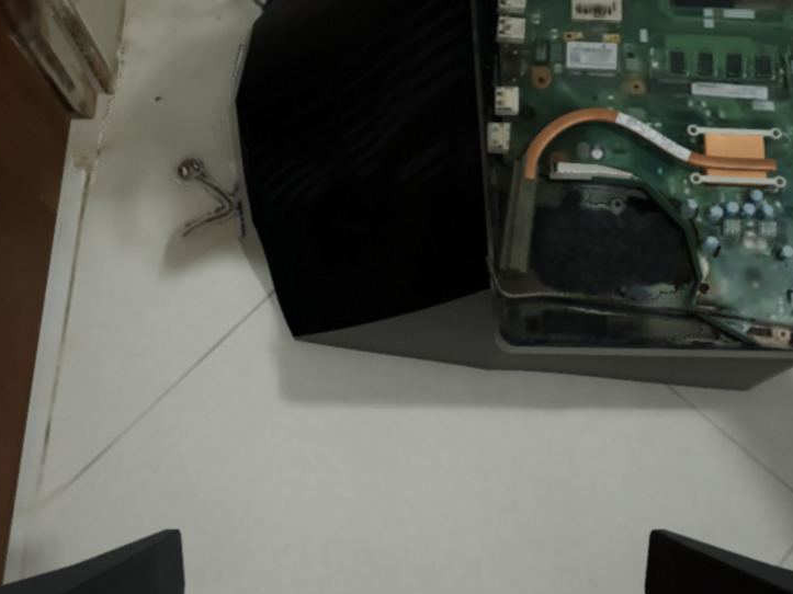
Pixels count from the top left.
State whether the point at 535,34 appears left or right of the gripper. right
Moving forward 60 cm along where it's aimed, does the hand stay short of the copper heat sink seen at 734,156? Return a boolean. False
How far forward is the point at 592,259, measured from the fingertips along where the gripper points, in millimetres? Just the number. 250
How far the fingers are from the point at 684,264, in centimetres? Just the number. 28.7
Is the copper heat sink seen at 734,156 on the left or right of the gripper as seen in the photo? right
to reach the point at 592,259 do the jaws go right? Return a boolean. True
